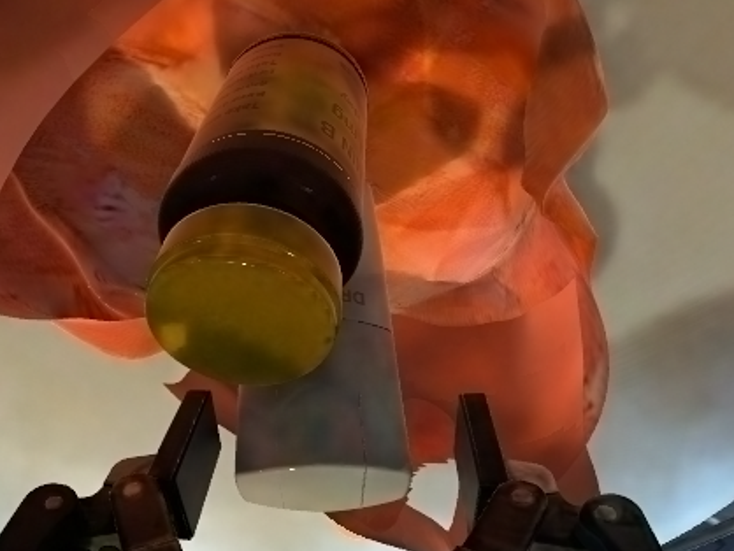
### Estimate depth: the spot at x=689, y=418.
35.0 cm

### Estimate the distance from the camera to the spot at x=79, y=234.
23.0 cm

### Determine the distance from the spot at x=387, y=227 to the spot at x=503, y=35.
9.3 cm

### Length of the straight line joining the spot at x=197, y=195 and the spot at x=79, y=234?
14.4 cm

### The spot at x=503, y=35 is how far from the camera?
17.3 cm

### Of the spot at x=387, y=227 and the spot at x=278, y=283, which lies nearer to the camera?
The spot at x=278, y=283

